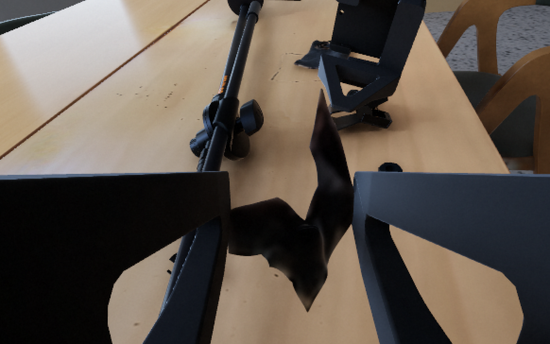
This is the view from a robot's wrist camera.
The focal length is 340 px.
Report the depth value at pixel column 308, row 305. 99 mm.
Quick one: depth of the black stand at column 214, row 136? 328 mm.
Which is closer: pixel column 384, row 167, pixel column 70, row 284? Pixel column 70, row 284.
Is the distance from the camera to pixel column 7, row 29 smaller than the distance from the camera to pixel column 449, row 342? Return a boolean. False
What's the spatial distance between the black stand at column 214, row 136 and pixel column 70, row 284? 307 mm.
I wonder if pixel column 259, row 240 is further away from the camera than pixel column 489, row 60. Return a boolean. False
